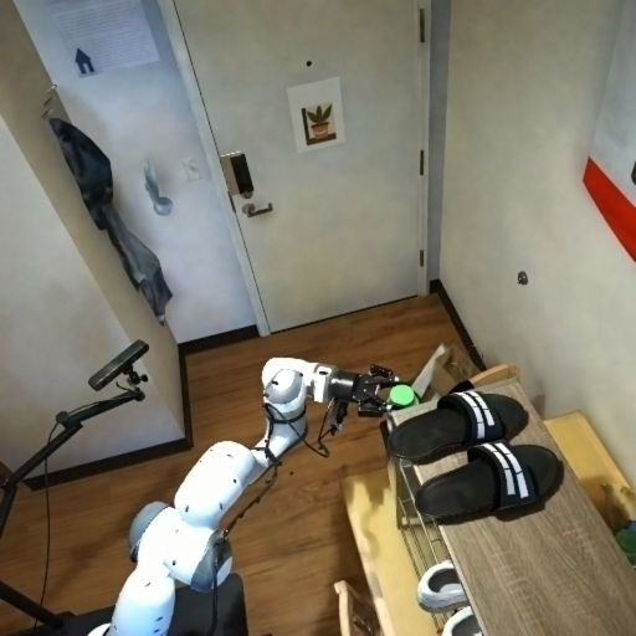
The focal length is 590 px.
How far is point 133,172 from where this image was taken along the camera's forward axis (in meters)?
2.460

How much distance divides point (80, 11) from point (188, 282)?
1.297 meters

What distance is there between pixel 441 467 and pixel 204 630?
0.874 m

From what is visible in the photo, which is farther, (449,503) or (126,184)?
(126,184)

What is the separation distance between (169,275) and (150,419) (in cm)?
69.9

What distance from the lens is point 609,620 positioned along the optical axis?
1005mm

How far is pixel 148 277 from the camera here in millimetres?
2673

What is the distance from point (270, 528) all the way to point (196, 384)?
0.920 metres

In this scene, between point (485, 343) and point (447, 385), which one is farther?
point (485, 343)

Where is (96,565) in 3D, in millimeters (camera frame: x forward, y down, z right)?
(2605, 1086, -972)

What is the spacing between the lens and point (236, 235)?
9.175 ft

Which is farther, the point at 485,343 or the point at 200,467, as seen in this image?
the point at 485,343

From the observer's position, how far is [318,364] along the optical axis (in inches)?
56.93

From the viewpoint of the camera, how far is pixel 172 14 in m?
2.047

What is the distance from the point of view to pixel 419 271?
324.8 centimetres

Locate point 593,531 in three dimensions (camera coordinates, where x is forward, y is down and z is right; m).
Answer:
(1.105, 0.396, 0.511)

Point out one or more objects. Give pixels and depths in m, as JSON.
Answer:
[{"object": "black slide", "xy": [410, 440], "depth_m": 1.252}]

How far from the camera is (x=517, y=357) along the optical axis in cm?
247.1
